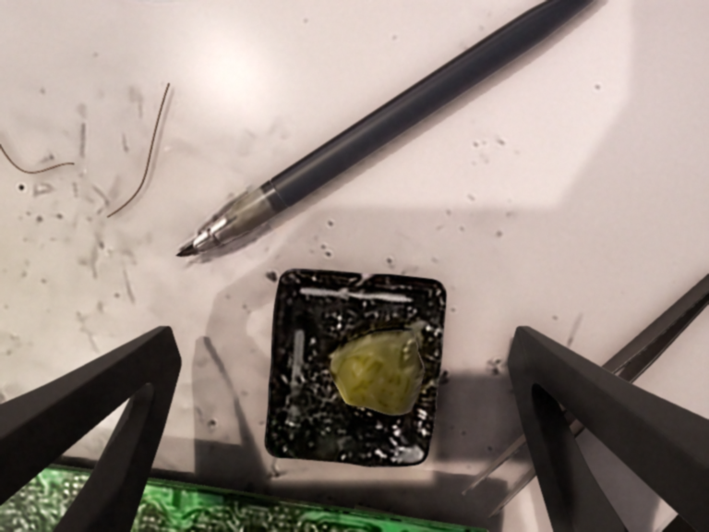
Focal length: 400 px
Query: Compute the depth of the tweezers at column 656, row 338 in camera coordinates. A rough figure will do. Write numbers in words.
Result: eleven centimetres
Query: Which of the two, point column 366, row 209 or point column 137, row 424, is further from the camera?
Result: point column 366, row 209
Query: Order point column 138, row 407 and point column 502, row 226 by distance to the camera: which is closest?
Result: point column 138, row 407
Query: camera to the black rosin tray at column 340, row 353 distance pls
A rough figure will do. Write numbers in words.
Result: eleven centimetres
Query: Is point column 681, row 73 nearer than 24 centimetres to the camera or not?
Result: yes
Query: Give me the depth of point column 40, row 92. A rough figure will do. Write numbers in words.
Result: eleven centimetres
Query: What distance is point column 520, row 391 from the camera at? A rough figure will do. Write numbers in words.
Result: ten centimetres
